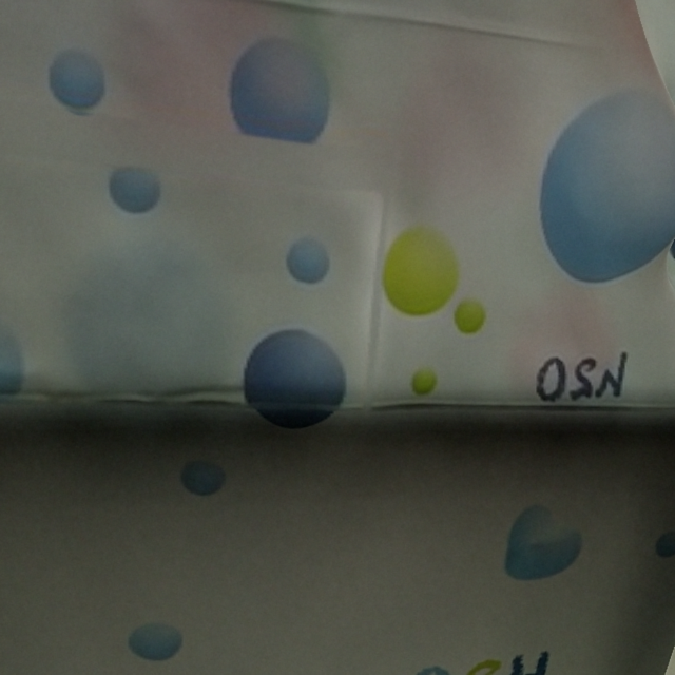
### From the camera, how far is point (674, 668)?
1.088 m

